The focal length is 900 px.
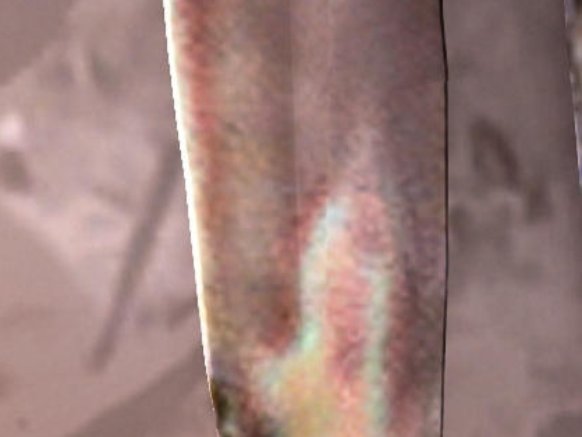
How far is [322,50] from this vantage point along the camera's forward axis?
11.1 cm

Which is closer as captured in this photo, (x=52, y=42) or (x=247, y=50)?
(x=247, y=50)

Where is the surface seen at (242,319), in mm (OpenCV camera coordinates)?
(-6, 12, 110)

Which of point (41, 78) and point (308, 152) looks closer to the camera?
point (308, 152)

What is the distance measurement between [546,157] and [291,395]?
0.252ft

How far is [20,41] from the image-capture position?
15.6 centimetres

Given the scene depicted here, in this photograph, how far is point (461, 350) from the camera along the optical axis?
0.556ft

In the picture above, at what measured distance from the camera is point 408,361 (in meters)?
0.11

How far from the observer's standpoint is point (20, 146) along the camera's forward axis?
159 mm

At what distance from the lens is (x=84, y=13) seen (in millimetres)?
156

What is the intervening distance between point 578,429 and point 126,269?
0.09 meters

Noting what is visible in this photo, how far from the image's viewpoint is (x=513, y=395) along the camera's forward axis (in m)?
0.17

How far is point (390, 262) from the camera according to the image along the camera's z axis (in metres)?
0.11

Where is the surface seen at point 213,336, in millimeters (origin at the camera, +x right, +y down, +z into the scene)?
(-9, 14, 110)

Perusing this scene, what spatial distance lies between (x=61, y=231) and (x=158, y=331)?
2.5cm

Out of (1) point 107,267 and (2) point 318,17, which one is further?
(1) point 107,267

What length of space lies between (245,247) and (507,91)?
2.84 inches

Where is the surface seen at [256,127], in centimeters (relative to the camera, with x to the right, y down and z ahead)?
(-0.4, -1.1, 11.0)

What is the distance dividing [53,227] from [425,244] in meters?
0.08

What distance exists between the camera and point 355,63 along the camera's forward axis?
0.365ft
